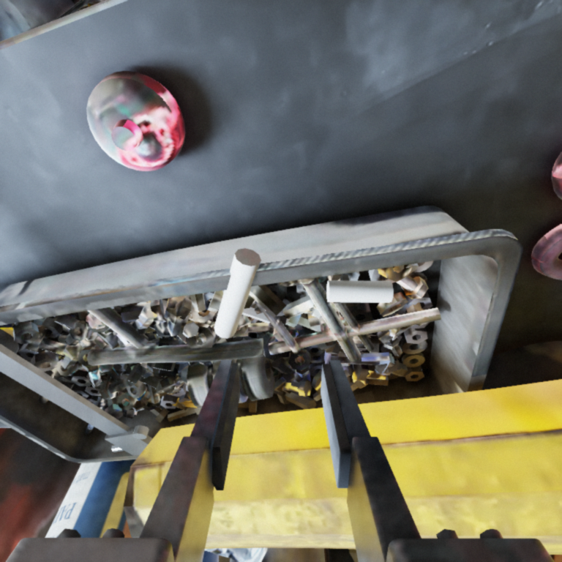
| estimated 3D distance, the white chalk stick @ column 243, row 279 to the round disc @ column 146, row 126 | 78 mm |
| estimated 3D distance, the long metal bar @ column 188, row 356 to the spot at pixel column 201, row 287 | 91 mm |
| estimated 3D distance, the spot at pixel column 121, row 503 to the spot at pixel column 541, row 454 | 340 mm |
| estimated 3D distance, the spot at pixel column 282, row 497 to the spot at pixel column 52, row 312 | 166 mm |
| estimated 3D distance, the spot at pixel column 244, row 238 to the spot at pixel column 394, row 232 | 86 mm |
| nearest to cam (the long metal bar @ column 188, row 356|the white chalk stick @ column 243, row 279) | The white chalk stick |
